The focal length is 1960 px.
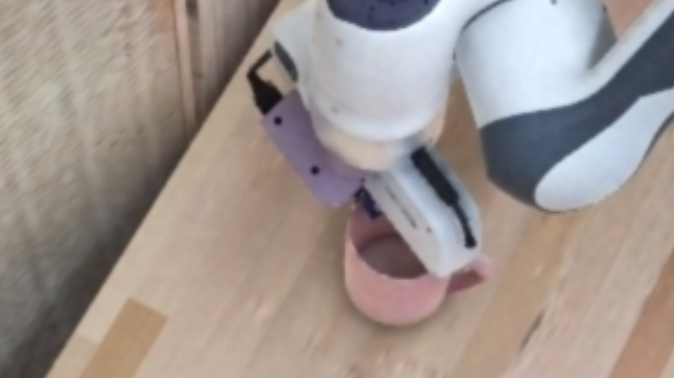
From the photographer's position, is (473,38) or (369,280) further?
(369,280)

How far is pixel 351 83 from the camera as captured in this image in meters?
1.166

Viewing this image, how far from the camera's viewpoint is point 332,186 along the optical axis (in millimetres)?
1314

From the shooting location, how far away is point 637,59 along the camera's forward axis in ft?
3.560

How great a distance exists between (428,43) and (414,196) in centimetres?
15.5

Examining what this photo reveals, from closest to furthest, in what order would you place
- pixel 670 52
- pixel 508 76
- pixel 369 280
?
pixel 670 52 → pixel 508 76 → pixel 369 280

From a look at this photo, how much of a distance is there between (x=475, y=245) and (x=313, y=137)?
0.141 metres

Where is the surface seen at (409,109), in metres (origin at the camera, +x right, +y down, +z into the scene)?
(0.045, -0.049, 1.202)

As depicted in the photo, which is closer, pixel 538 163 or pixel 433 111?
pixel 538 163

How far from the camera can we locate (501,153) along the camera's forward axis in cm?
114.2

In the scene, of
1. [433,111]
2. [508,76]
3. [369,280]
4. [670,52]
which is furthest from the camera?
[369,280]

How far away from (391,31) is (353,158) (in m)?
0.158

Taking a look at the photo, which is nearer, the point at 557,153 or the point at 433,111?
the point at 557,153

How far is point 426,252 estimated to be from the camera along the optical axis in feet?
4.255

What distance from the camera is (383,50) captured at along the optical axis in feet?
3.705

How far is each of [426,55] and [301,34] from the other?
0.155m

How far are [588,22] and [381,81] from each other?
12.6cm

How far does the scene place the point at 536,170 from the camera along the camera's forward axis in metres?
1.135

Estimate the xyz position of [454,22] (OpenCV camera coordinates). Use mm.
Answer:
(69, -98, 1151)

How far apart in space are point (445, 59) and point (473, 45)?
0.061ft

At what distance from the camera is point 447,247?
50.16 inches

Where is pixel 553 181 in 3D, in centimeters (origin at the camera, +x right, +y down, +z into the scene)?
(12.5, -0.4, 113.9)

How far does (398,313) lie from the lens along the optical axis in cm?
142.8
